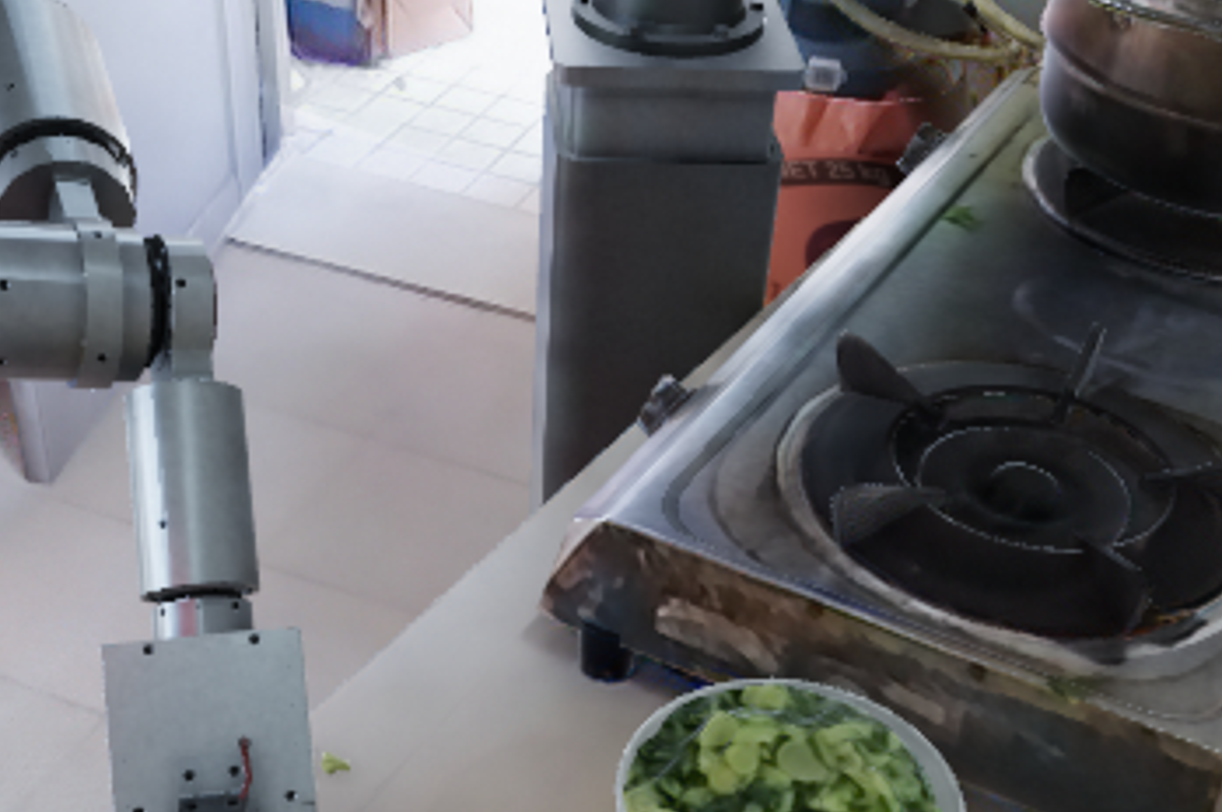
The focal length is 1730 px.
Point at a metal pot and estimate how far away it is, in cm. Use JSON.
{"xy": [1111, 92], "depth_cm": 108.1}
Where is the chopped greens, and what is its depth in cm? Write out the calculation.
Pixel: (779, 775)
Endpoints: (742, 740), (836, 787)
Size in pixels = √((836 - 742)² + (787 - 740)²) = 105 px
True size ≈ 4.8 cm
Distance from the camera = focal length × true size / size in pixels = 1730 × 4.8 / 105 = 79.1 cm
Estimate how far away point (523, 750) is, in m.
0.893
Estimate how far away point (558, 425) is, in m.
1.322
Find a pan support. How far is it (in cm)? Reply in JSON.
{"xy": [1192, 547], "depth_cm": 86.6}
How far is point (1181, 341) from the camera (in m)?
1.060
